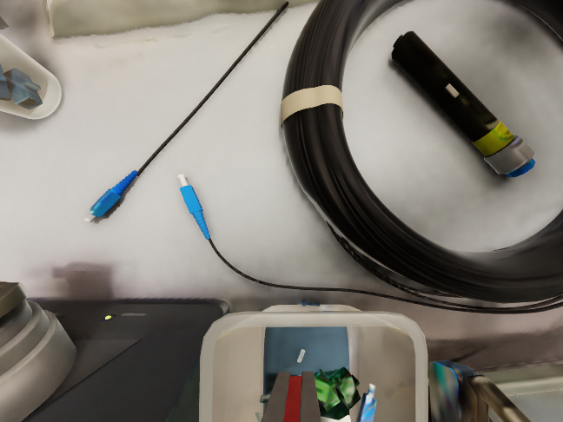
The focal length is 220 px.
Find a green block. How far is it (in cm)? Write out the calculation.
Location: (349, 391)
Endpoints: (333, 375), (358, 400)
Apparent size = sqrt((358 - 333)^2 + (400 - 375)^2) = 35 px
True size: about 2.8 cm
Distance = focal length * true size / apparent size = 220 * 2.8 / 35 = 17.6 cm
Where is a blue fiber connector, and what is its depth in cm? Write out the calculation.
Location: (192, 205)
Endpoints: (185, 185), (208, 239)
Apparent size = sqrt((208 - 185)^2 + (239 - 185)^2) = 59 px
True size: about 4.8 cm
Distance = focal length * true size / apparent size = 220 * 4.8 / 59 = 17.9 cm
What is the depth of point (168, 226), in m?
0.187
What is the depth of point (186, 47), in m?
0.190
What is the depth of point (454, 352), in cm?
19.4
